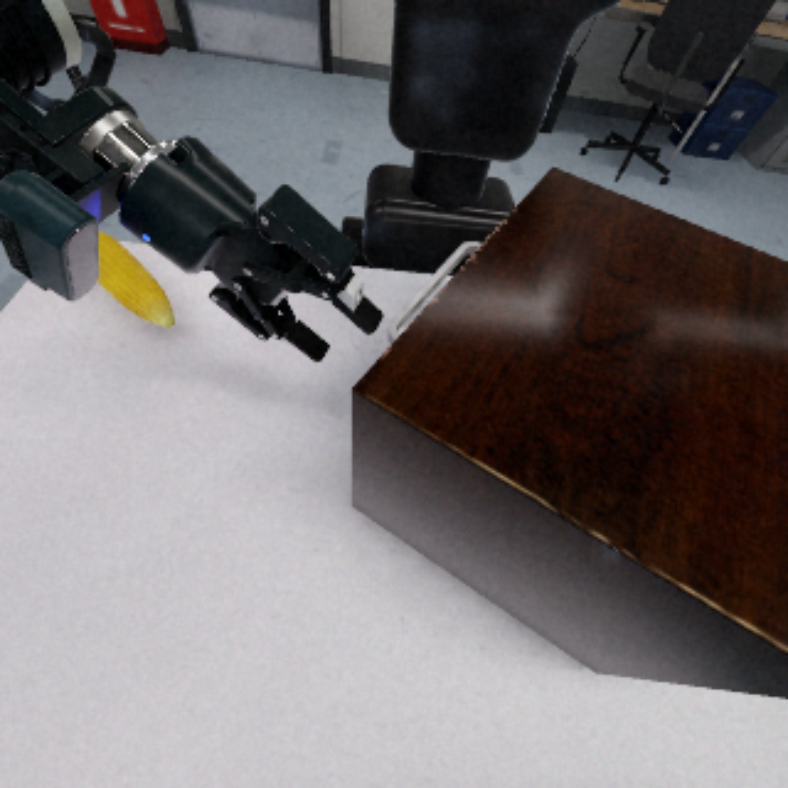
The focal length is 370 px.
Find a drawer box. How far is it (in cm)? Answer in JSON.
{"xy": [668, 400], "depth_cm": 22.0}
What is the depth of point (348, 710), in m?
0.282
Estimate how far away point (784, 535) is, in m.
0.181
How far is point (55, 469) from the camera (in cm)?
35.1
